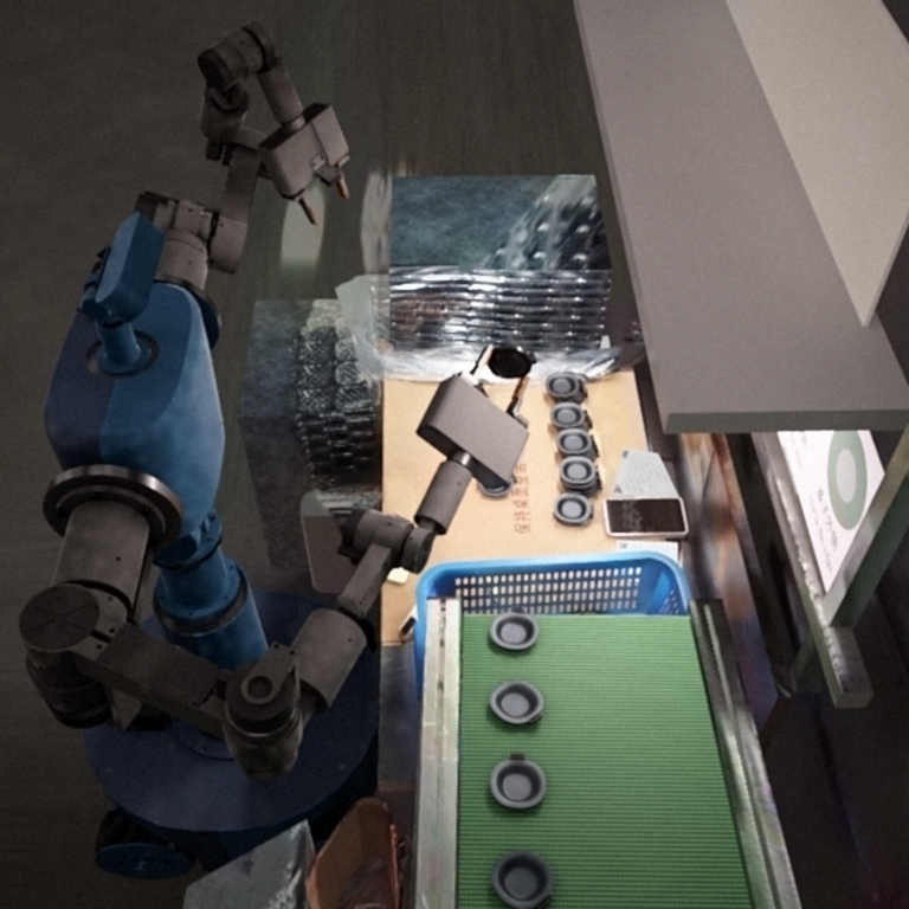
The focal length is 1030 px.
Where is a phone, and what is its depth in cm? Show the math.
Position in the image: (668, 520)
Endpoints: (604, 517), (685, 517)
Apparent size = 685 - 604 = 81 px
Real size: about 13.4 cm
Distance from the camera = focal length * real size / apparent size = 1030 * 13.4 / 81 = 170.4 cm
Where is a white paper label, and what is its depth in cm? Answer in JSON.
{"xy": [653, 477], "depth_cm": 179.5}
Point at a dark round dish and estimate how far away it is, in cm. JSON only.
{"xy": [498, 366], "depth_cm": 139.9}
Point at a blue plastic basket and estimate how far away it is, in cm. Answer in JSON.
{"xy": [653, 563], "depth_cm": 154.9}
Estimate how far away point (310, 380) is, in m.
2.212
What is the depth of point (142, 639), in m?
1.068
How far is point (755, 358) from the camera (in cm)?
104.6
